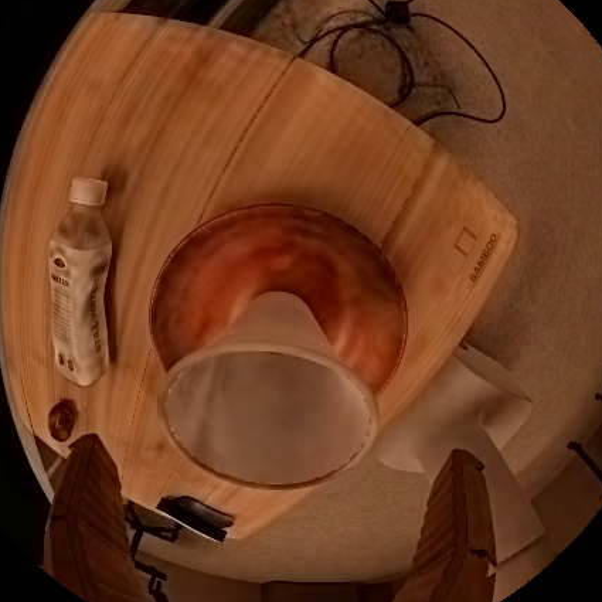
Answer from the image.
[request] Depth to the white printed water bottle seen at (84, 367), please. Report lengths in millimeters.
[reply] 201
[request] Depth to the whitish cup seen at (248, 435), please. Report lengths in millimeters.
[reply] 158
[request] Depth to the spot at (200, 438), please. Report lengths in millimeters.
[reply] 133
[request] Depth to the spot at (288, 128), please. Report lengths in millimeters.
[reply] 186
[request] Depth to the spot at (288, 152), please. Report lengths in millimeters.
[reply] 193
